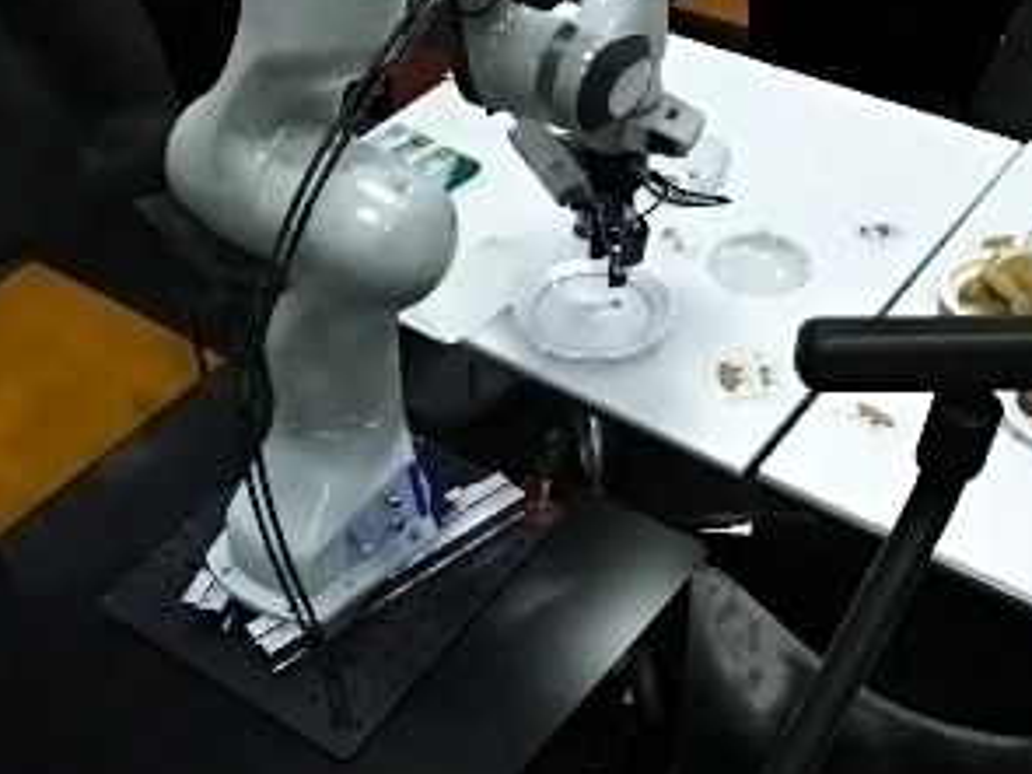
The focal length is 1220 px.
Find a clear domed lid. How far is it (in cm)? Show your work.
Location: (743, 264)
Opposite edges: (706, 262), (810, 262)
Span in the image = 810 − 706 = 104 px
True span ≈ 12.4 cm
Distance = focal length × true span ÷ span in the image = 1220 × 12.4 ÷ 104 = 145.5 cm
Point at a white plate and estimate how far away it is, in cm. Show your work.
Location: (540, 295)
Opposite edges: (510, 309), (675, 309)
Span in the image = 675 − 510 = 165 px
True span ≈ 19.2 cm
Distance = focal length × true span ÷ span in the image = 1220 × 19.2 ÷ 165 = 142.0 cm
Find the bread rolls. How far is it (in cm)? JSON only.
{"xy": [1030, 285], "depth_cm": 134.3}
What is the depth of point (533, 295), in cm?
146.3
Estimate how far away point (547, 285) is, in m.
1.48
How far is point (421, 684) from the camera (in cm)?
109.9
